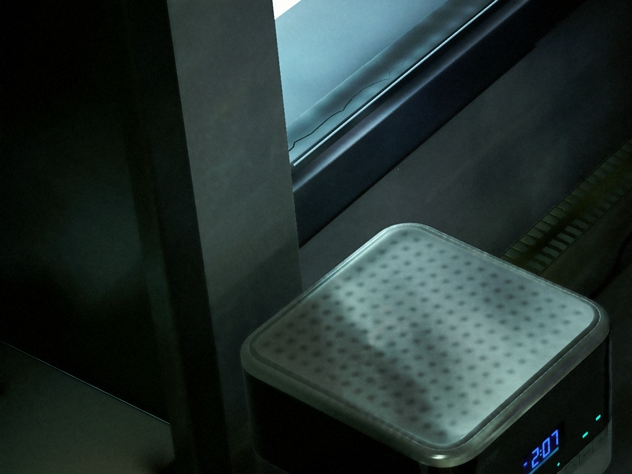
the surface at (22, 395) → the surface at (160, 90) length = 0.3 m.
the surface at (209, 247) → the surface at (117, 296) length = 0.5 m.
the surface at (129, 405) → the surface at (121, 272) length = 0.1 m.
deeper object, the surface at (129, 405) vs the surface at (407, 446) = The surface at (407, 446).
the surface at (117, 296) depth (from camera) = 1.2 m.
